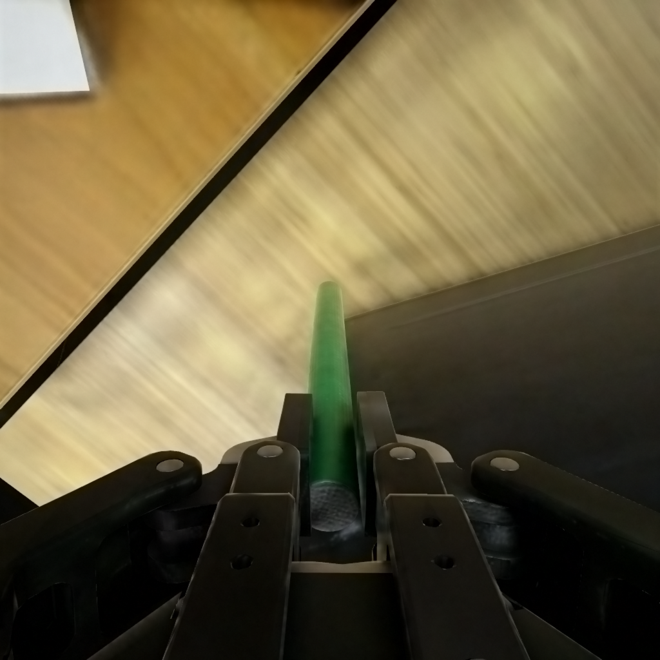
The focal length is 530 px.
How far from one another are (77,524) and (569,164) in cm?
33.5

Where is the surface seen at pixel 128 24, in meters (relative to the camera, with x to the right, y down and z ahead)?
(-0.089, -0.135, 0.235)

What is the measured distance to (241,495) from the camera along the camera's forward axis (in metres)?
0.083

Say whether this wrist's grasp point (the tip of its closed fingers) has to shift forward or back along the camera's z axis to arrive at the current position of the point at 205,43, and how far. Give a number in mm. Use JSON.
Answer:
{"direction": "forward", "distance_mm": 85}

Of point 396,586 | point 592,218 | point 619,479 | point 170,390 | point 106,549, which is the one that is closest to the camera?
point 396,586

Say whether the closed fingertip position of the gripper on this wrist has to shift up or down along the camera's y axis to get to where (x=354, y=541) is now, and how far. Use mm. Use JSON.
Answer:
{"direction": "down", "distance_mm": 29}

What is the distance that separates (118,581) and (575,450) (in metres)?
0.121

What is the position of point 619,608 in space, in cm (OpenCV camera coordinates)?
(4.7, 4.6, 8.7)

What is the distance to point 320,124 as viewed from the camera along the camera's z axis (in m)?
0.321

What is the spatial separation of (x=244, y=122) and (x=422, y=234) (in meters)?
0.141

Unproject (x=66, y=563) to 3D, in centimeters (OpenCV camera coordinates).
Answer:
(-4.0, 3.5, 8.1)

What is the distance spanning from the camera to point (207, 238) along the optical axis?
1.121 ft

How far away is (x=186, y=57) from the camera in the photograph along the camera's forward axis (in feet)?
0.785

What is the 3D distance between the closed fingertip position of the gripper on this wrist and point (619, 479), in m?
0.075

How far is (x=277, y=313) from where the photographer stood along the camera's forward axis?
1.172 feet

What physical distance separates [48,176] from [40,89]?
1.51 inches

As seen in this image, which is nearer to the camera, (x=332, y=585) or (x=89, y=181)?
(x=332, y=585)

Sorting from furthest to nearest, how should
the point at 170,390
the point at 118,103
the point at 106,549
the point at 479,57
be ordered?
the point at 170,390 > the point at 479,57 > the point at 118,103 > the point at 106,549

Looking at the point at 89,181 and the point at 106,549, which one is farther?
the point at 89,181

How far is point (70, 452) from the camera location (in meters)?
0.390

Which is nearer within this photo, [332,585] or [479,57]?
[332,585]

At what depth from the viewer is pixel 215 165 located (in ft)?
0.835

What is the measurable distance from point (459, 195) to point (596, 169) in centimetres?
8.5

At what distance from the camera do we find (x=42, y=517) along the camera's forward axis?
0.275 feet

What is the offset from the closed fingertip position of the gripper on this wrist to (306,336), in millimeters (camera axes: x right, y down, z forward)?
(-18, -23, 210)

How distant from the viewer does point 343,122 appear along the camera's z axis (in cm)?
32.0

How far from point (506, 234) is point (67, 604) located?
0.318 meters
